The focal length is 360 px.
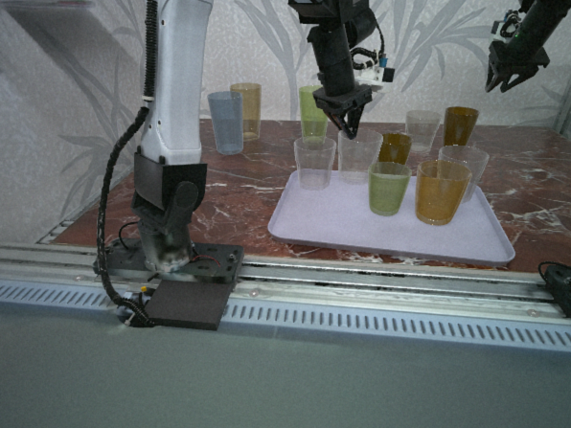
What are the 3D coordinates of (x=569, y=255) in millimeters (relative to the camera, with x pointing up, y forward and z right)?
(-63, 542, 436)

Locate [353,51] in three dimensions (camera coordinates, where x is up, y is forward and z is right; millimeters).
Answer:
(286, 630, 119)

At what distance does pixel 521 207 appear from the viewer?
66.7 cm

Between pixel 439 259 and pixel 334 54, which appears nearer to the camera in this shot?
pixel 439 259

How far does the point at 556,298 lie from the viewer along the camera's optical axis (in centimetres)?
46.0

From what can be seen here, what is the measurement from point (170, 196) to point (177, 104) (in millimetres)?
107

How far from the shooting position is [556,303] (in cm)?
45.9

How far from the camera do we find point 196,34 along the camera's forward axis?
0.394 m

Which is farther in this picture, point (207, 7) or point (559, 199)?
point (559, 199)

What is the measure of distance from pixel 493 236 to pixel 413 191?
17.9 centimetres

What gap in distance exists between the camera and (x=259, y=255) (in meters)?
0.551

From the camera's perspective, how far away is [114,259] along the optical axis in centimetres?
49.8

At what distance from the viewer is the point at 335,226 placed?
610 millimetres

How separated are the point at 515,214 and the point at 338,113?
37.2cm

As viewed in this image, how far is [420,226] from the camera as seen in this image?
607 millimetres

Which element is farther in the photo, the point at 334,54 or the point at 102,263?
the point at 334,54

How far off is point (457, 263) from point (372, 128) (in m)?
0.633
